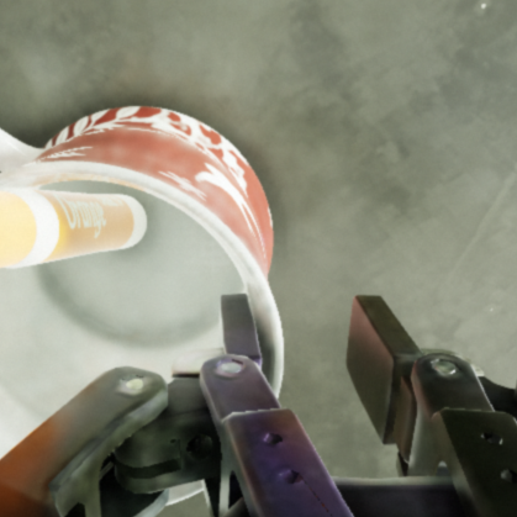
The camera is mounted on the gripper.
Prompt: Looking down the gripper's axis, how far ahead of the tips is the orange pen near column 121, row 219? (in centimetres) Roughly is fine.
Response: 3 cm.

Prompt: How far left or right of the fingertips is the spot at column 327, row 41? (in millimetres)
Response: 16 mm to the right.

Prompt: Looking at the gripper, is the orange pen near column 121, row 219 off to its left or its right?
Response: Left.

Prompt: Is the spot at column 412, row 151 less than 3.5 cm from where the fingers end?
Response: No.

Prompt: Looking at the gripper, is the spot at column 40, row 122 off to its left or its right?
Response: Left.

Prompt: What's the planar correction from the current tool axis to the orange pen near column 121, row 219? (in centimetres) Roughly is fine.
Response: 5 cm to the left, 2 cm up.

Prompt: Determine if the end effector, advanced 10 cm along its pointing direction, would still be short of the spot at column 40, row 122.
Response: No.

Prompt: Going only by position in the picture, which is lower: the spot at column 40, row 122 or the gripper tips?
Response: The gripper tips.

